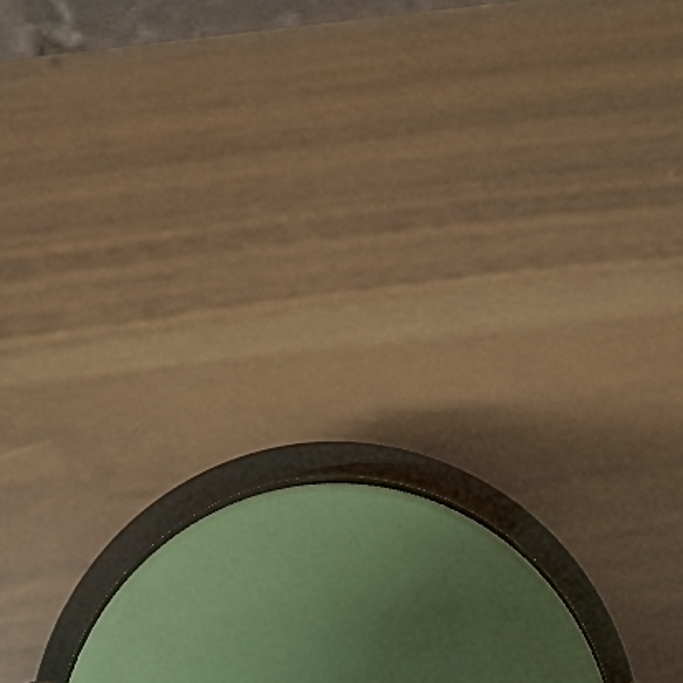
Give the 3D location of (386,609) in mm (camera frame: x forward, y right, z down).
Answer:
(124, 5, 32)

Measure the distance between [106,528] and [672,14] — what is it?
0.17 meters

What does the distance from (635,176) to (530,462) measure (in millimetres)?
69

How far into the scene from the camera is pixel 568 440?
22.3cm

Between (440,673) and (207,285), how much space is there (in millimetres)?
127

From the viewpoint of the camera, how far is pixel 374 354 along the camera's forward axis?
227 mm

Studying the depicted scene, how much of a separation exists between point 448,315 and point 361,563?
11.0 centimetres

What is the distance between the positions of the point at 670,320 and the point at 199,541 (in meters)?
0.14

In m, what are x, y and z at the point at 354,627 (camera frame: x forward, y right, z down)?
(0.123, 0.002, 0.034)

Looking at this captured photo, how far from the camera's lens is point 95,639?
128mm

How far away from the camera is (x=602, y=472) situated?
221 mm

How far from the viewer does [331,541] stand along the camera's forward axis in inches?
5.07

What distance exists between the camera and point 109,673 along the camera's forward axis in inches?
4.93

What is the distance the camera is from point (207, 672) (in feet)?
0.40

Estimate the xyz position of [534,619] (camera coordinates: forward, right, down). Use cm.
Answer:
(12.8, 2.4, 3.4)

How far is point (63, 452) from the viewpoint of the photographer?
8.68 inches

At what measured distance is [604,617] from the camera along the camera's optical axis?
0.15m
